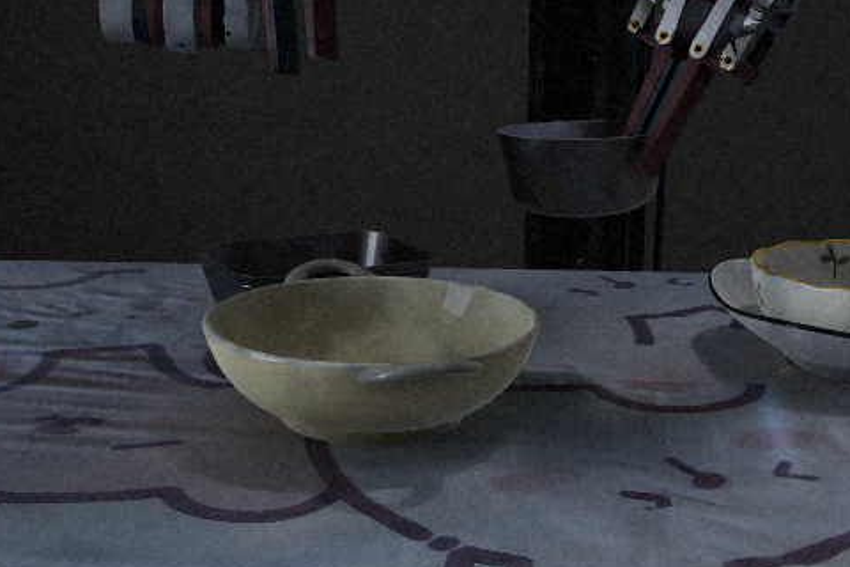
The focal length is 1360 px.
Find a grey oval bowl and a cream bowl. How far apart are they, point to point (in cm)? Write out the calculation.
Grey oval bowl: pixel (571, 185), depth ≈ 72.1 cm
Cream bowl: pixel (388, 358), depth ≈ 76.8 cm
Offset across the image ≈ 13.7 cm
Depth offset = 76.8 - 72.1 = 4.7 cm
Distance = √(offset across the image² + depth offset²) = √(13.7² + 4.7²) = 14.5 cm
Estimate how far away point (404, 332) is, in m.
0.783
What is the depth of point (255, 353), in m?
0.644
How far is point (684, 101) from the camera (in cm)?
72.3
